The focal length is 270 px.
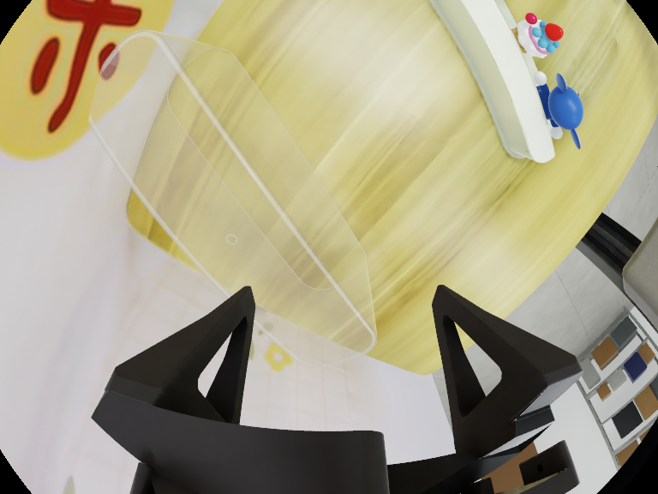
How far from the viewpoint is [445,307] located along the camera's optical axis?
11.1 centimetres

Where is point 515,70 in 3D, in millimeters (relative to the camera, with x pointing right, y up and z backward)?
(174, 165, -167)

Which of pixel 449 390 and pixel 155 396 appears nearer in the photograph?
pixel 155 396

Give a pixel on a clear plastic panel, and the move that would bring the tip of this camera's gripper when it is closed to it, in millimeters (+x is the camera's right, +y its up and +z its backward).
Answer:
[180,166], offset (-96, 71, -12)

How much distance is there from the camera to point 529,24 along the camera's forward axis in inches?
5.03

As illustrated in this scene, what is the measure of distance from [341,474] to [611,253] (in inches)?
27.32

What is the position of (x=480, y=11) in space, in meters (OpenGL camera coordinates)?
(0.133, 0.207, -0.141)

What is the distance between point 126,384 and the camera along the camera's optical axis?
0.05 meters

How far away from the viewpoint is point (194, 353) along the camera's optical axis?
0.07 meters

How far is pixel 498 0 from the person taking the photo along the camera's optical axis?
0.495 ft

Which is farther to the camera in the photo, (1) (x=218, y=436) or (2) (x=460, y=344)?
(2) (x=460, y=344)

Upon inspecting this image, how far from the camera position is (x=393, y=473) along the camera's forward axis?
6.6 cm

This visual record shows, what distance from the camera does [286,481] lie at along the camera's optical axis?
0.115 feet

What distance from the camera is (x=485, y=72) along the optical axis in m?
0.19

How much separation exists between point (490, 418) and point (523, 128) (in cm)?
25.8

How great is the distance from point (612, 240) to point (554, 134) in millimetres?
438

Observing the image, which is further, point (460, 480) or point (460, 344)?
point (460, 344)

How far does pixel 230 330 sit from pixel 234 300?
0.043ft
